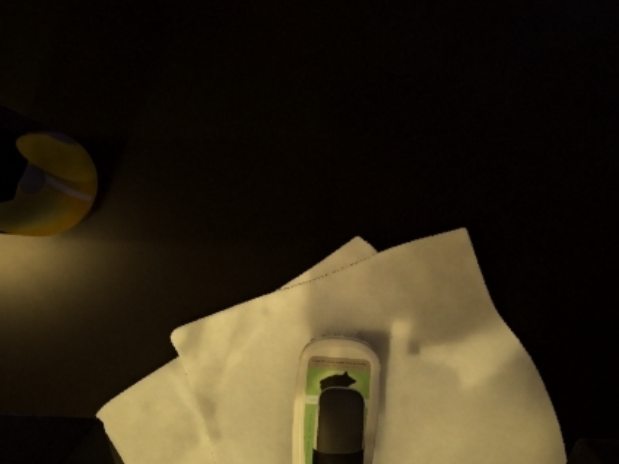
Of the two, the white scrub brush at <348, 419> and pixel <586, 54>, which is closest to the camera?
A) pixel <586, 54> B) the white scrub brush at <348, 419>
Answer:
B) the white scrub brush at <348, 419>
From the camera's point of view, is pixel <495, 397> more than 8.8 cm away?
A) Yes B) No
Answer:
A) Yes
So is pixel <393, 172> further from the camera than 50 cm, would you say?
A) No B) Yes
Answer:
A) No
I want to know how far pixel <18, 24> is from the camera.
A) 38.0 cm B) 23.4 cm
Answer:
B) 23.4 cm
Looking at this photo, what's the depth of pixel <532, 197>?
A) 8.2 cm B) 21.5 cm C) 34.8 cm D) 13.3 cm
Answer:
B) 21.5 cm
What's the depth to pixel <302, 276>?
A) 79.9 cm B) 21.6 cm C) 41.5 cm D) 153.7 cm
Answer:
B) 21.6 cm
